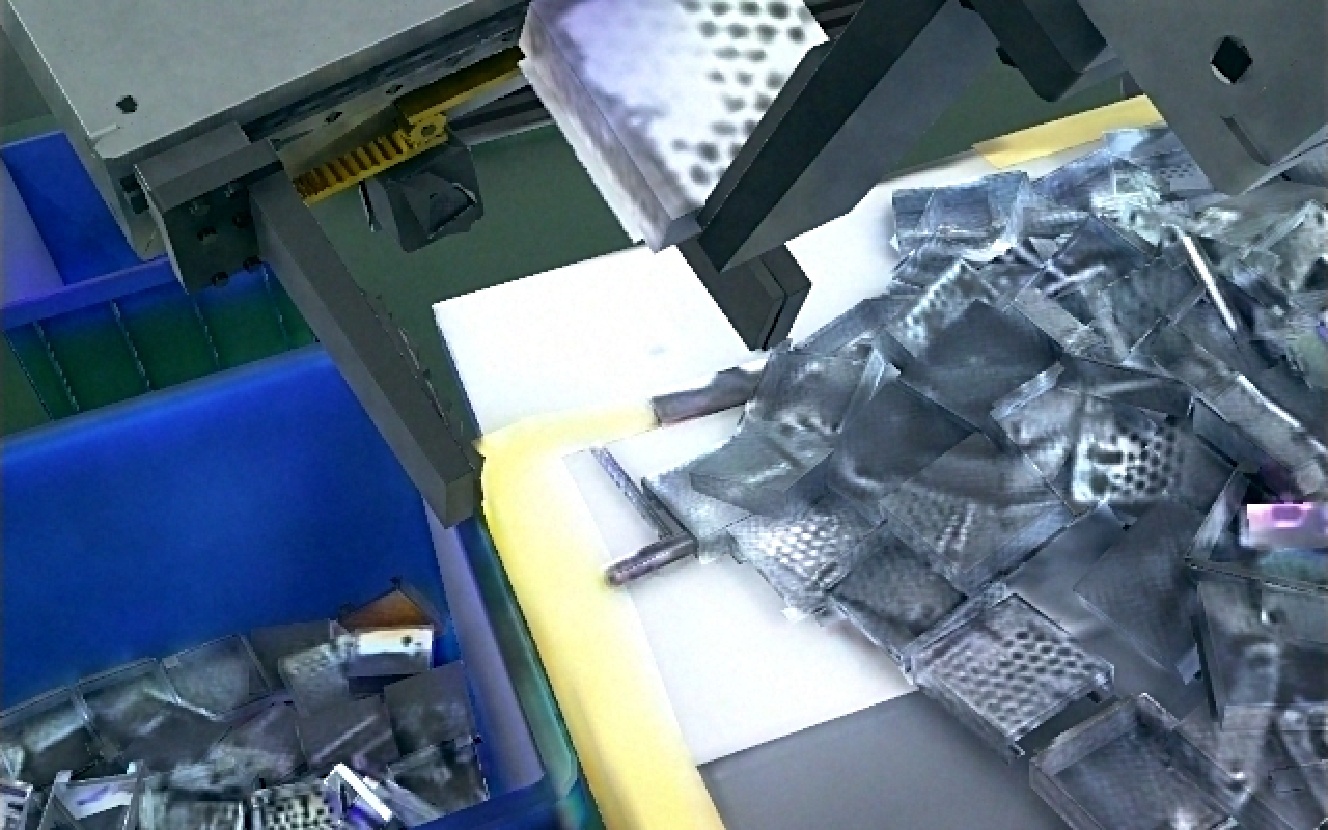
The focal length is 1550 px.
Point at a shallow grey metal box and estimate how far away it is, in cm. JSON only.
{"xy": [980, 681], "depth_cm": 45.8}
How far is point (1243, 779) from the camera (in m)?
0.409
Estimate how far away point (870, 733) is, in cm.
46.4
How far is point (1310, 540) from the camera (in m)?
0.441
